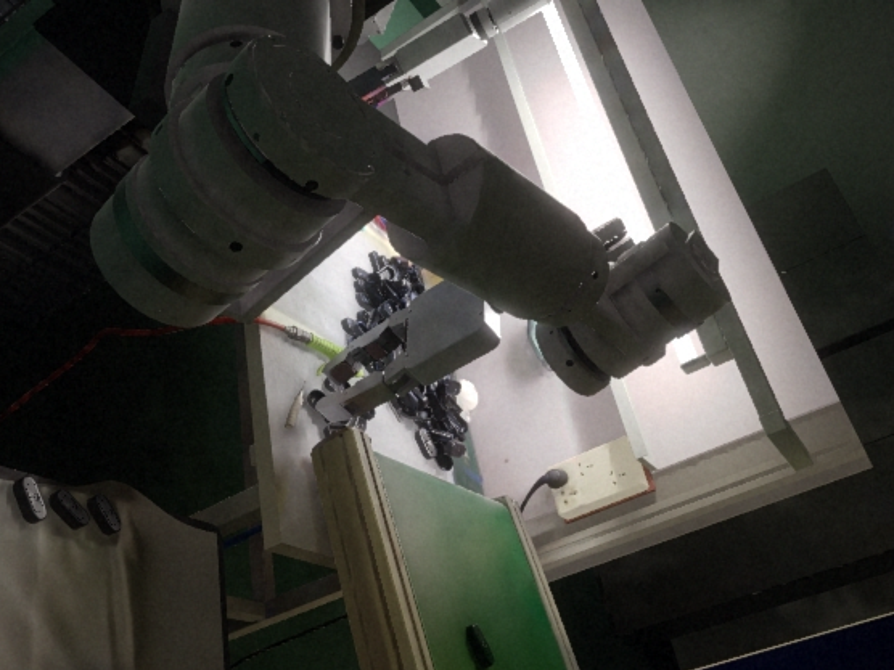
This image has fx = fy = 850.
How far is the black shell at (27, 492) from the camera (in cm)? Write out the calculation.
Real span ≈ 5.6 cm
Edge pixels: (21, 477), (38, 521)
Span in the image = √((38 − 21)² + (521 − 477)²) = 47 px
Depth = focal length × real span / span in the image = 850 × 5.6 / 47 = 101.3 cm
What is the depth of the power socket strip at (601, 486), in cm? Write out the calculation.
Real span ≈ 10.3 cm
Edge pixels: (588, 451), (610, 507)
Span in the image = √((610 − 588)² + (507 − 451)²) = 60 px
Depth = focal length × real span / span in the image = 850 × 10.3 / 60 = 145.9 cm
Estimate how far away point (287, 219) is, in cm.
49.6
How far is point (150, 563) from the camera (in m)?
1.135
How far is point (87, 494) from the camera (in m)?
1.096
